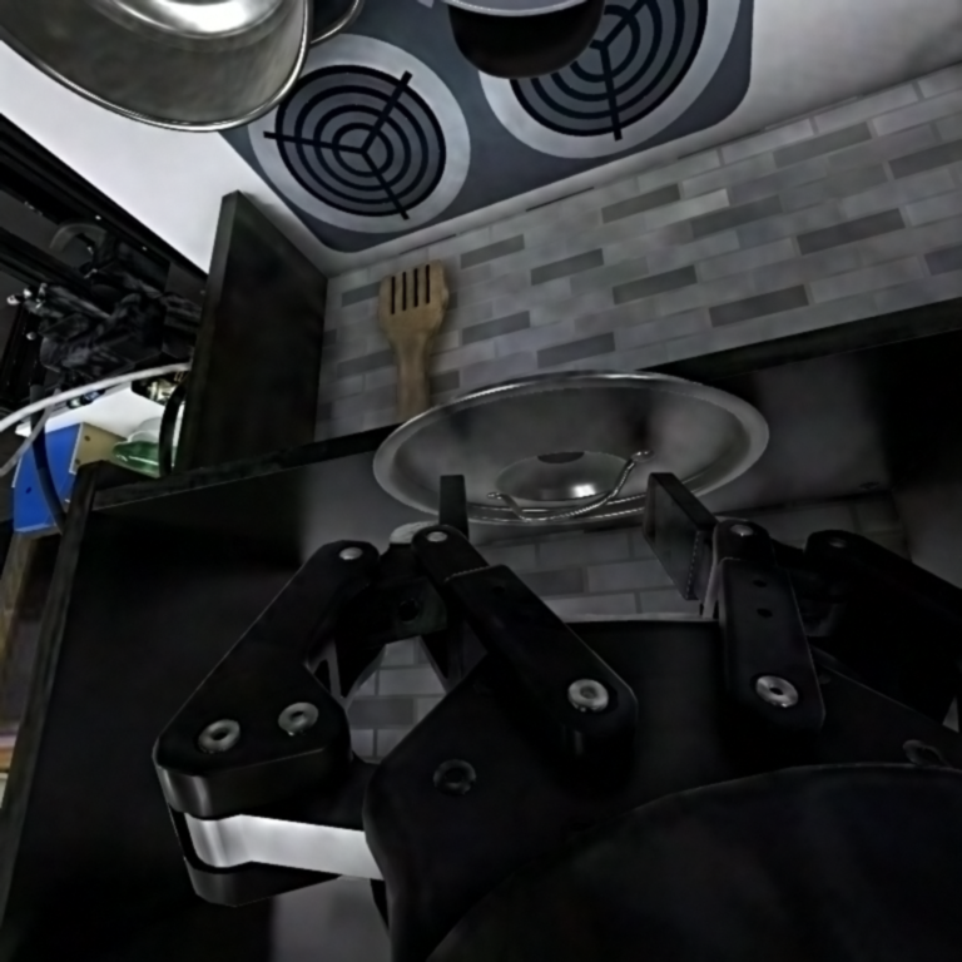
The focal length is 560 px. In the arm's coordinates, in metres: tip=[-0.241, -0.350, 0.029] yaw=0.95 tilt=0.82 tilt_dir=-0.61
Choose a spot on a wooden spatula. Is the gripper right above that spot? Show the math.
Wooden spatula: pixel (416, 293)
Spot straight below the gripper: (549, 453)
Error right in the image ≈ -0.053 m
Error up in the image ≈ -0.122 m (measured in the arm's xy plane; from this camera angle, the point appears above the landing spot)
Image right, in the arm's axes = (cos(yaw), sin(yaw)) = (cos(0.95), sin(0.95)) = (0.582, 0.813)
Image up, in the arm's axes = (-sin(yaw), cos(yaw)) = (-0.813, 0.582)
Move = error right × image right + error up × image up = -0.053 × (0.582, 0.813) + (-0.122) × (-0.813, 0.582) = (0.068, -0.114) m
Goal = tip + move = (-0.241, -0.350) + (0.068, -0.114) = (-0.173, -0.464) m
Distance to move = √(0.068² + (-0.114)²) = 0.133 m
Lined up (within 0.02 m)? 0.133 ≥ 0.02, so no
